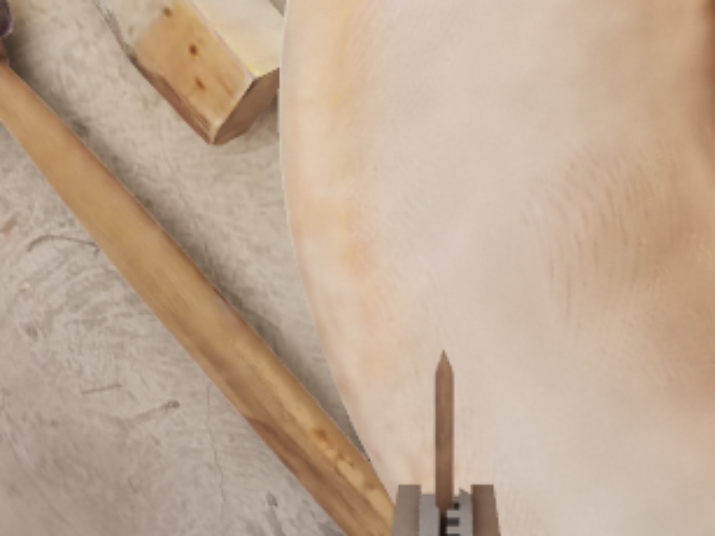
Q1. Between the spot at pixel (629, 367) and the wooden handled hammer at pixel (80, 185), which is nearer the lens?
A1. spot at pixel (629, 367)

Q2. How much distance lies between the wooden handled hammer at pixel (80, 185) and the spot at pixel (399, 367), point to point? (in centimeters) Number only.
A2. 34.1

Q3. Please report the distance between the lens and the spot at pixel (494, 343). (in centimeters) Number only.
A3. 26.7

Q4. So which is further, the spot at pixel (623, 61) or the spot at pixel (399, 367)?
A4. spot at pixel (623, 61)

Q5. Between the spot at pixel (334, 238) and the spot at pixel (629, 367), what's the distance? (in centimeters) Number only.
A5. 9.9

